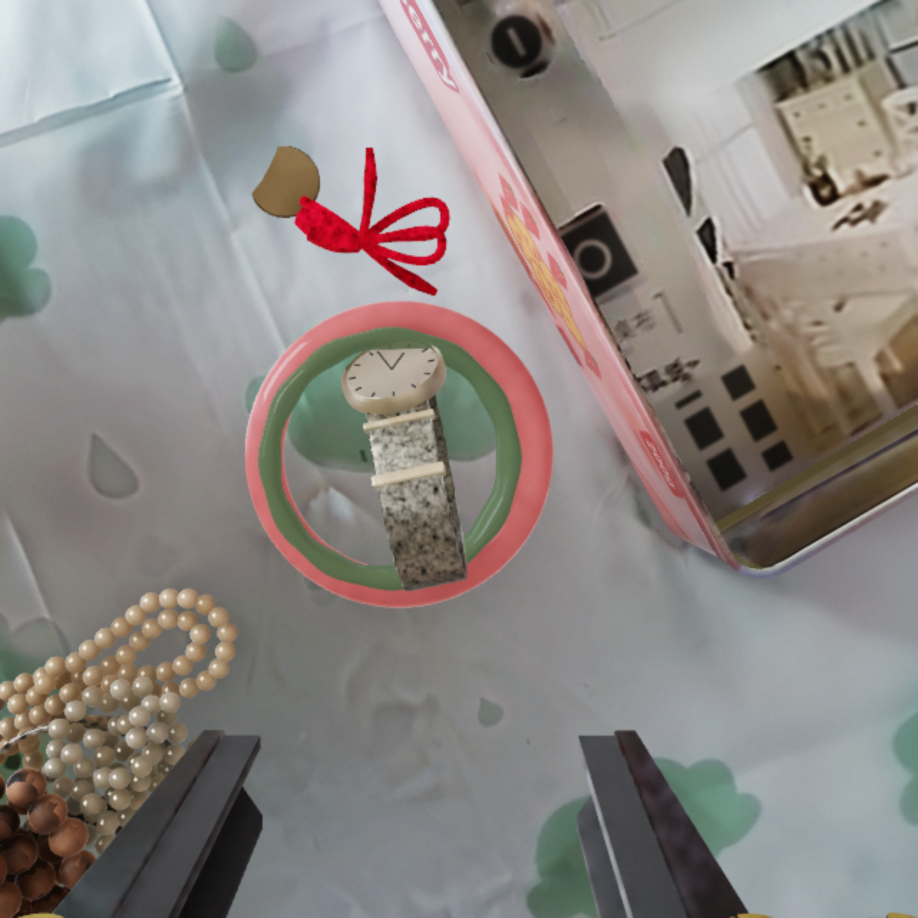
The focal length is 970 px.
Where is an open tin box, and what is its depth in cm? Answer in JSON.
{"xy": [871, 472], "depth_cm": 26.9}
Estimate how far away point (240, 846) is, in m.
0.18
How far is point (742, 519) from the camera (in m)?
0.29
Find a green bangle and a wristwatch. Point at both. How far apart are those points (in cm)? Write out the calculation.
Green bangle: at (303, 544), depth ≈ 25.0 cm
Wristwatch: at (420, 498), depth ≈ 23.3 cm
Offset across the image ≈ 3.3 cm
Depth offset = 25.0 - 23.3 = 1.7 cm
Total distance = sqrt(offset across the image^2 + depth offset^2) = sqrt(3.3^2 + 1.7^2) = 3.7 cm
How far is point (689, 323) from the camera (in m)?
0.28
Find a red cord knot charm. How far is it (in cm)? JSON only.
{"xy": [291, 194], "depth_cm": 26.9}
